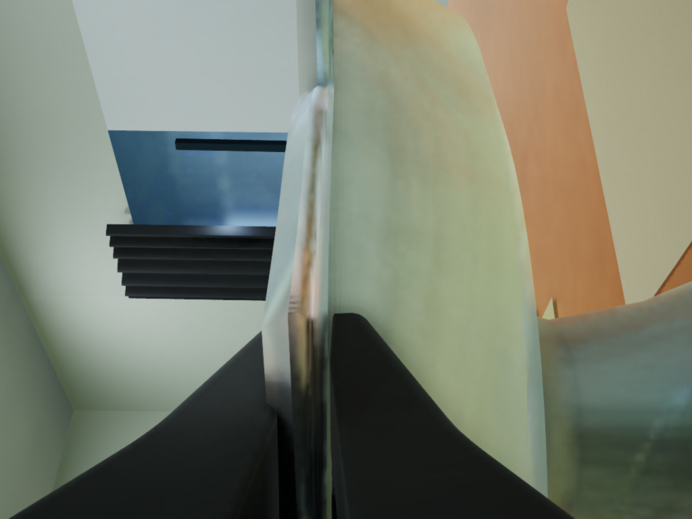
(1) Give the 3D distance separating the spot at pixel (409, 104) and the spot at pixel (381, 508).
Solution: It comes to 8.5 cm.
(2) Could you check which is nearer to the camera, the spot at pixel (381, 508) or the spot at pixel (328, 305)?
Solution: The spot at pixel (381, 508), I think.
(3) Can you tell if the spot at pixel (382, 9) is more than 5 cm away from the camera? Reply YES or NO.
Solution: YES
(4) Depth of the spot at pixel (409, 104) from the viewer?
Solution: 11.6 cm.
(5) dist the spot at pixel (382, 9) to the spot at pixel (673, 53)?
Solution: ~33.5 cm
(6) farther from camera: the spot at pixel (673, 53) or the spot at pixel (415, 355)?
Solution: It would be the spot at pixel (673, 53).
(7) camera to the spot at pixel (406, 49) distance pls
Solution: 12.5 cm or so.
